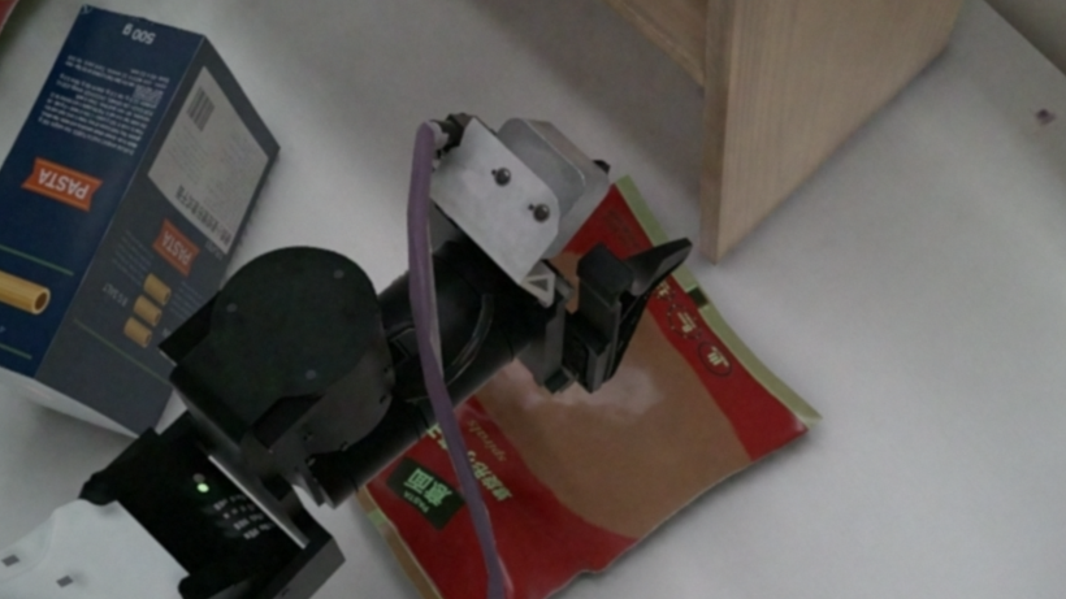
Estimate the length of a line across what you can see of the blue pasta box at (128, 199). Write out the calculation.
True size ≈ 20.7 cm
Opposite edges: (23, 395), (212, 44)
Apparent size = √((212 - 23)² + (395 - 44)²) = 399 px
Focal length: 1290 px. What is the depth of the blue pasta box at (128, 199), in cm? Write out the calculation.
Distance = focal length · true size / apparent size = 1290 · 20.7 / 399 = 66.9 cm
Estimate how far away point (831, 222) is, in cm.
75.4
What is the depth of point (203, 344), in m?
0.434
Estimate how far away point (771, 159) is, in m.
0.676
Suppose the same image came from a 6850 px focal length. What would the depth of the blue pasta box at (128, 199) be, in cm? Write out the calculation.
Distance = focal length · true size / apparent size = 6850 · 20.7 / 399 = 355.4 cm
